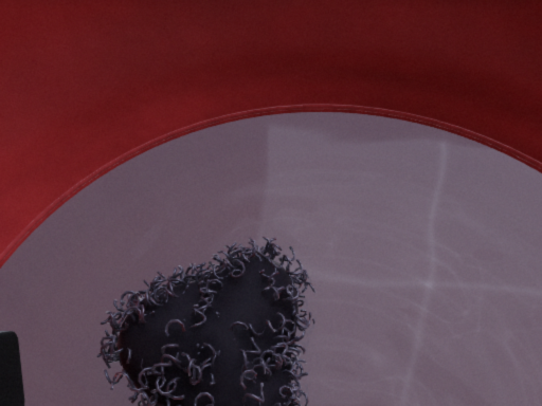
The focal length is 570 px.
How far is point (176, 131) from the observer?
0.246m

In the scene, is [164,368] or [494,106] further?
[494,106]

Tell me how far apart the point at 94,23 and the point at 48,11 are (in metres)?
0.018

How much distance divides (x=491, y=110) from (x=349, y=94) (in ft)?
0.197

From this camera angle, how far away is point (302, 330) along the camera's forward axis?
0.195 meters

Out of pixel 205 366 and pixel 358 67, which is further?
pixel 358 67

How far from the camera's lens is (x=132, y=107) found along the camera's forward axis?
24.0 centimetres

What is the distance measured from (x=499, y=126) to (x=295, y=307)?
11.9 centimetres

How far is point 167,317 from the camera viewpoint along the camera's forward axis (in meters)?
0.179

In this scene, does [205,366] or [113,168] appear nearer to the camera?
[205,366]

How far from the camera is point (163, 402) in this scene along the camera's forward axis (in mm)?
174

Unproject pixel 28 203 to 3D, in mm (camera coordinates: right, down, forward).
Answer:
(-93, 0, 220)

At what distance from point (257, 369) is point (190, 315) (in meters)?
0.027

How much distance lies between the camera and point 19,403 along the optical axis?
0.302 feet

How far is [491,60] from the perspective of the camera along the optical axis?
0.234m

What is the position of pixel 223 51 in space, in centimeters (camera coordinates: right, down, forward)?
(-2.0, -6.5, 24.4)

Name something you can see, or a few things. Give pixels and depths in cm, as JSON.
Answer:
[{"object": "grey steel wool scrubber", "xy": [164, 350], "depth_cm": 17.4}]

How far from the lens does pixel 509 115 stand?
239 mm
